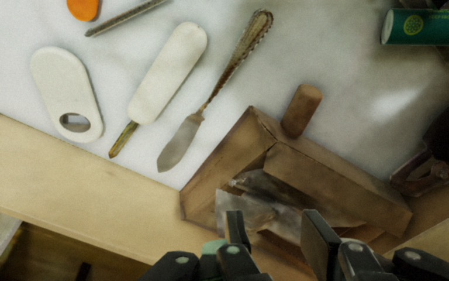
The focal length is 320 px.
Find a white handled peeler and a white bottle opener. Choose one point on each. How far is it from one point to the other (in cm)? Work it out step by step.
White handled peeler: at (183, 59), depth ≈ 26.5 cm
White bottle opener: at (62, 68), depth ≈ 28.4 cm
Gap across the image ≈ 10.9 cm
Depth gap = 28.4 - 26.5 = 1.9 cm
Distance = √(gap across the image² + depth gap²) = √(10.9² + 1.9²) = 11.1 cm
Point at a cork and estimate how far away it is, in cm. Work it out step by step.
Pixel: (293, 126)
Edge pixels: (288, 135), (313, 86)
Apparent span = √((313 - 288)² + (135 - 86)²) = 55 px
Actual span ≈ 4.9 cm
Depth = focal length · actual span / apparent span = 320 · 4.9 / 55 = 28.5 cm
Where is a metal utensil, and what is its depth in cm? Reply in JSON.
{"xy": [258, 24], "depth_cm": 25.9}
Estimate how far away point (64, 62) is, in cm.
28.0
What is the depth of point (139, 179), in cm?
37.2
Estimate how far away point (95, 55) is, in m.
0.286
